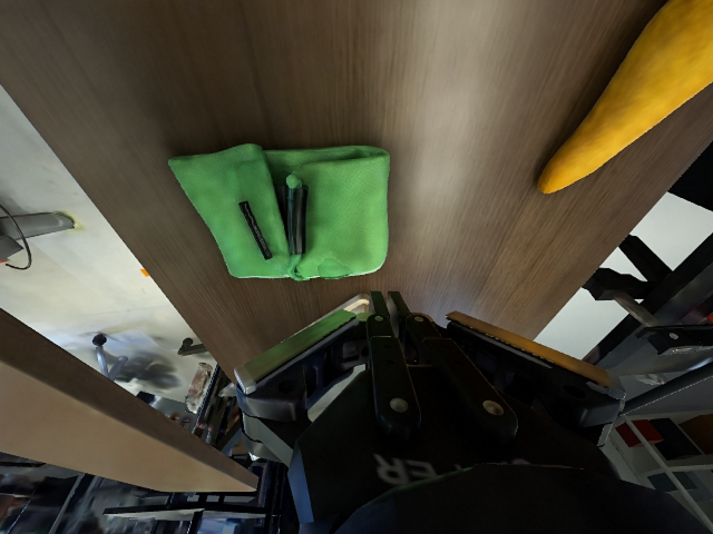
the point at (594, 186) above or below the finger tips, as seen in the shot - above
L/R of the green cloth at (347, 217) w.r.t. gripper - left
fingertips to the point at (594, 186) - right by 17 cm, up by 8 cm, forward by 5 cm
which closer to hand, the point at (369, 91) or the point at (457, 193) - the point at (457, 193)
